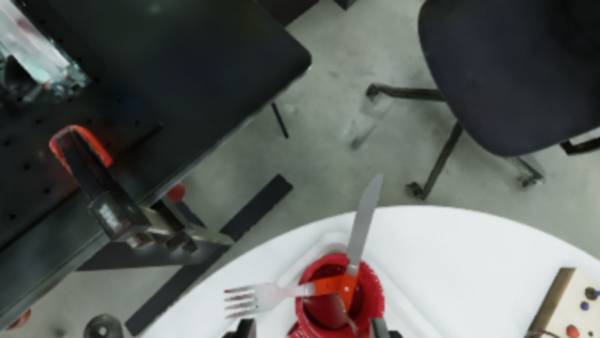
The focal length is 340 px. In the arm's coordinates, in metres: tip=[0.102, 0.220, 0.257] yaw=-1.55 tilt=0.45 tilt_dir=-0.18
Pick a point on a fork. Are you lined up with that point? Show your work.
Fork: at (267, 300)
Spot straight below the gripper: (302, 290)
Gap right in the image ≈ -0.034 m
Gap up in the image ≈ 0.000 m
Image right, in the arm's axes = (cos(yaw), sin(yaw)) = (cos(-1.55), sin(-1.55)) = (0.021, -1.000)
Image up, in the arm's axes = (-sin(yaw), cos(yaw)) = (1.000, 0.021)
Move = gap right * image right + gap up * image up = -0.034 * (0.021, -1.000) + 0.000 * (1.000, 0.021) = (-0.001, 0.034) m
Target = tip + move = (0.102, 0.220) + (-0.001, 0.034) = (0.101, 0.254) m
Distance to move = sqrt((-0.001)^2 + 0.034^2) = 0.034 m
Lined up (within 0.02 m)? 0.034 >= 0.02, so no
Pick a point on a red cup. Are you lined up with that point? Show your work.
Red cup: at (303, 328)
Spot straight below the gripper: (302, 290)
Gap right in the image ≈ -0.001 m
Gap up in the image ≈ -0.028 m
Image right, in the arm's axes = (cos(yaw), sin(yaw)) = (cos(-1.55), sin(-1.55)) = (0.021, -1.000)
Image up, in the arm's axes = (-sin(yaw), cos(yaw)) = (1.000, 0.021)
Move = gap right * image right + gap up * image up = -0.001 * (0.021, -1.000) + (-0.028) * (1.000, 0.021) = (-0.028, 0.000) m
Target = tip + move = (0.102, 0.220) + (-0.028, 0.000) = (0.074, 0.220) m
Distance to move = sqrt((-0.028)^2 + 0.000^2) = 0.028 m
Lined up (within 0.02 m)? 0.028 >= 0.02, so no
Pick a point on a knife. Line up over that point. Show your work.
Knife: at (353, 255)
Spot straight below the gripper: (302, 290)
Gap right in the image ≈ 0.049 m
Gap up in the image ≈ 0.039 m
Image right, in the arm's axes = (cos(yaw), sin(yaw)) = (cos(-1.55), sin(-1.55)) = (0.021, -1.000)
Image up, in the arm's axes = (-sin(yaw), cos(yaw)) = (1.000, 0.021)
Move = gap right * image right + gap up * image up = 0.049 * (0.021, -1.000) + 0.039 * (1.000, 0.021) = (0.040, -0.048) m
Target = tip + move = (0.102, 0.220) + (0.040, -0.048) = (0.142, 0.172) m
Distance to move = sqrt(0.040^2 + (-0.048)^2) = 0.062 m
Lined up to begin with (within 0.02 m)? 0.062 >= 0.02, so no
